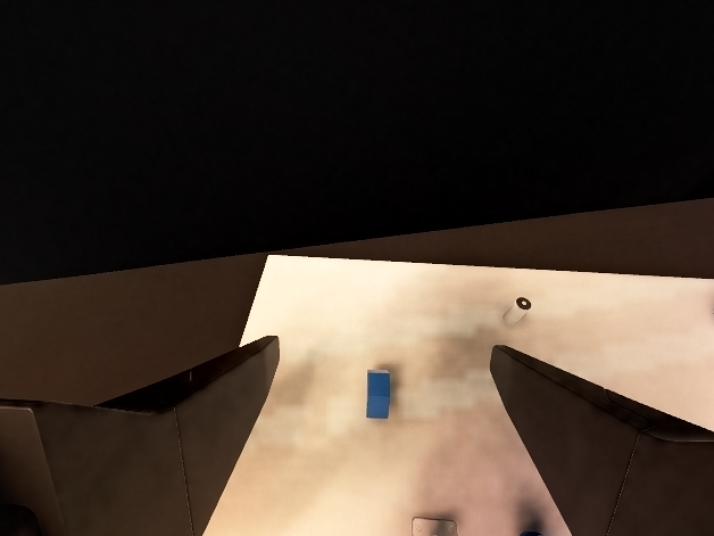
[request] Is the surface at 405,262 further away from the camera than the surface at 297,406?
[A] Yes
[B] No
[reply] A
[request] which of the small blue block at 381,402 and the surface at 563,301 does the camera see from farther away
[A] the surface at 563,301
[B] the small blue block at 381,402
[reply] A
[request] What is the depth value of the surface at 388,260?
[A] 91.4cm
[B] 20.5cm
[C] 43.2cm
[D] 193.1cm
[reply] B
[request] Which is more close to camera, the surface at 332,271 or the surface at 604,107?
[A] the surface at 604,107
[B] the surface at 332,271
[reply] B
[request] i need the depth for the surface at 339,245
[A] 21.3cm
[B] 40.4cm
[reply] A
